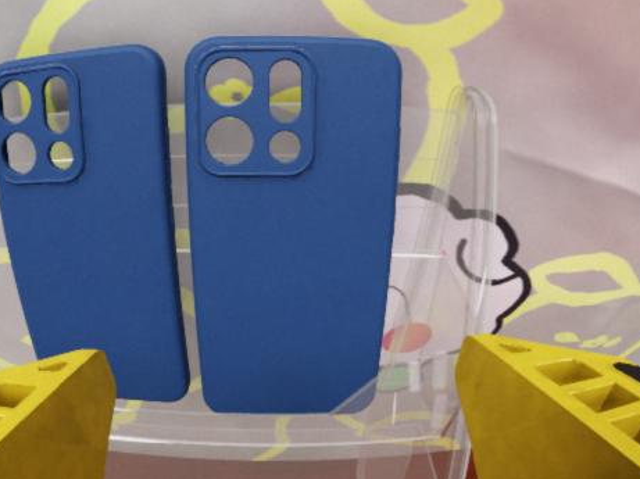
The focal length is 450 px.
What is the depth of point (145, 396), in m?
0.186
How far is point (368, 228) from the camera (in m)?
0.155
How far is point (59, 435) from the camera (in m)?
0.070
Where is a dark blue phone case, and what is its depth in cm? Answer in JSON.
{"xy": [279, 238], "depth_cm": 15.5}
